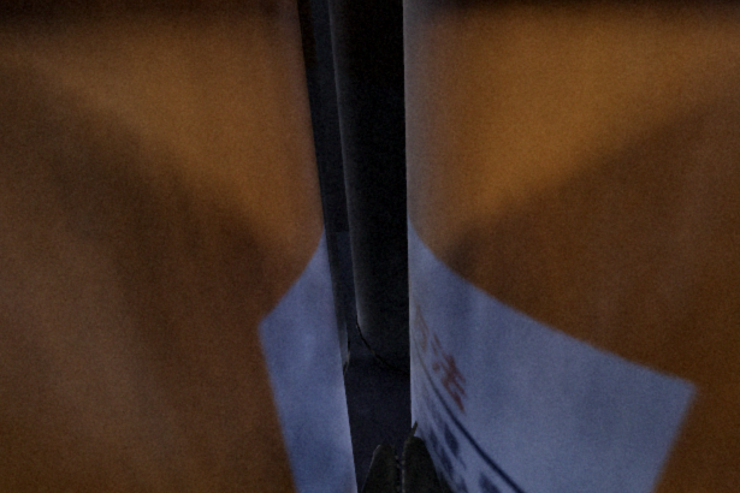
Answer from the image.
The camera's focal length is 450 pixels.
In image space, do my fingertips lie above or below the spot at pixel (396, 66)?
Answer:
Below
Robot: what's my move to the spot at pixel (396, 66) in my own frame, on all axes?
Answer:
Left by 0.1 inches / up by 2.6 inches / forward by 4.2 inches
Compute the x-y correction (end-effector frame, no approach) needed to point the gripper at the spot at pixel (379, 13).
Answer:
Left by 0.3 inches / up by 3.2 inches
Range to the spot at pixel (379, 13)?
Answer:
6.0 inches
